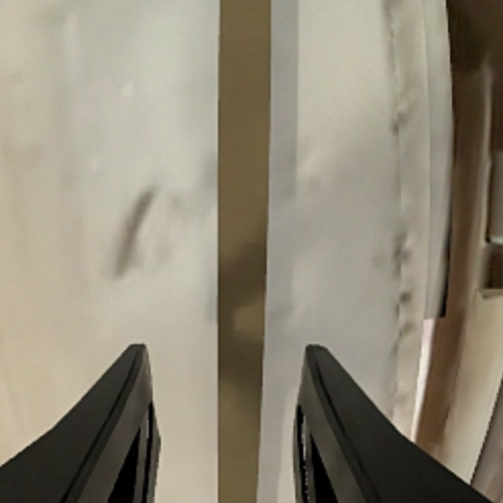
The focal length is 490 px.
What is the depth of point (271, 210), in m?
0.116
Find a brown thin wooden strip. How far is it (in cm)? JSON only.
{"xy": [235, 106], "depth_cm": 10.1}
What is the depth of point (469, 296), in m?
0.227
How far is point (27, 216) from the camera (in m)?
0.116
